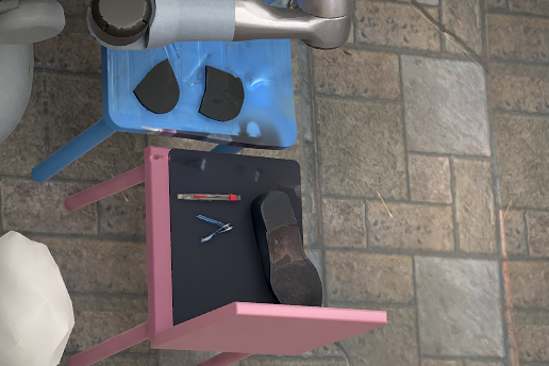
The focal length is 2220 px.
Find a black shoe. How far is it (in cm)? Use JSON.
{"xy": [288, 282], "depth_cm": 432.7}
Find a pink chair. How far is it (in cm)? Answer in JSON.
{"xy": [229, 319], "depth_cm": 398.2}
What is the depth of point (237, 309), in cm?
394.6
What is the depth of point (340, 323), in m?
4.074
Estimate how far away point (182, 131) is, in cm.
429.5
